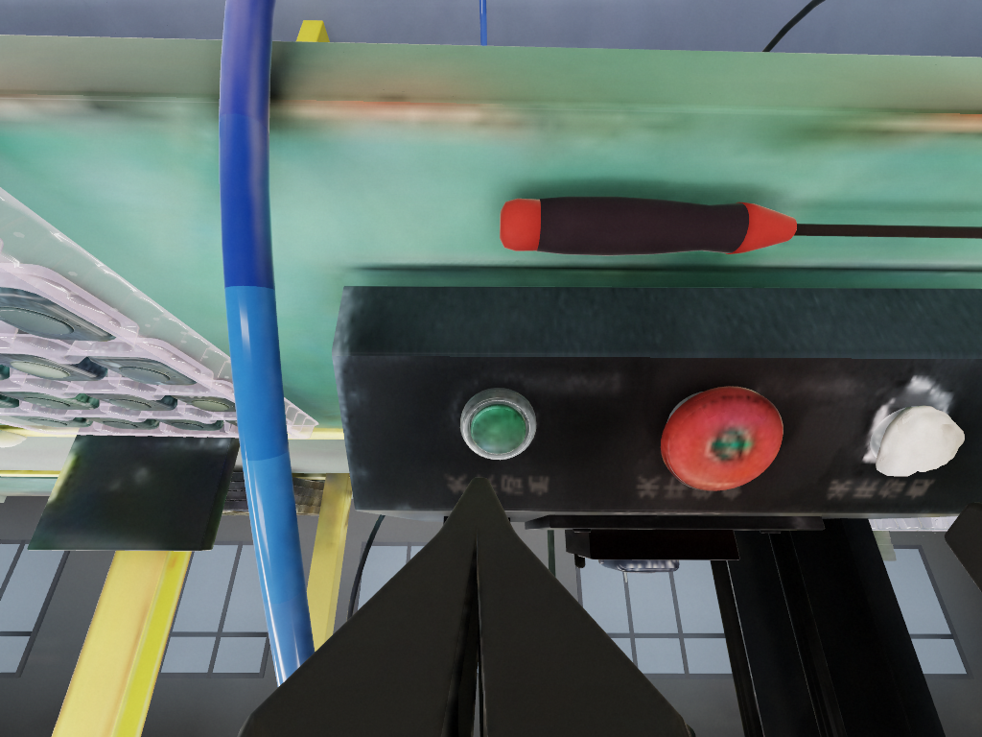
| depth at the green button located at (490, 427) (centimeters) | 13.8 |
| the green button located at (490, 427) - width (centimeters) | 2.0 |
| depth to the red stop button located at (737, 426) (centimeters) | 12.7 |
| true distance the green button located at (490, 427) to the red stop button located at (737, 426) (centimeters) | 8.3 |
